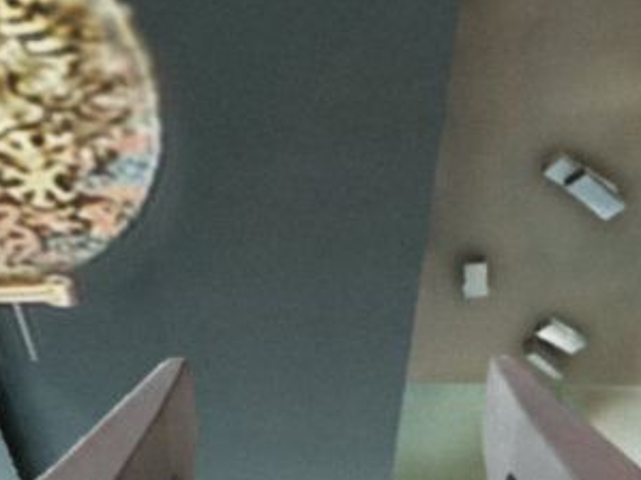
### How much depth separates point (262, 446) from point (612, 241)? Measure in cm. Round it. Reply in plain English.
The difference in camera distance, point (612, 241) minus point (262, 446), is 7 centimetres.

### Please report the distance between the lens and point (28, 438). Measure in cm. Round it. Reply in plain English.
The z-distance from the camera to point (28, 438) is 28 centimetres.

### Point (97, 129) is it farther from camera than point (545, 333)? (Y/N)
N

### In three-dimensional space, how far apart are the small grey block seen at (586, 187) and point (545, 333)? Measure in cm. Round it. Reply in plain English.
The vector from the small grey block seen at (586, 187) to point (545, 333) has a length of 10 centimetres.

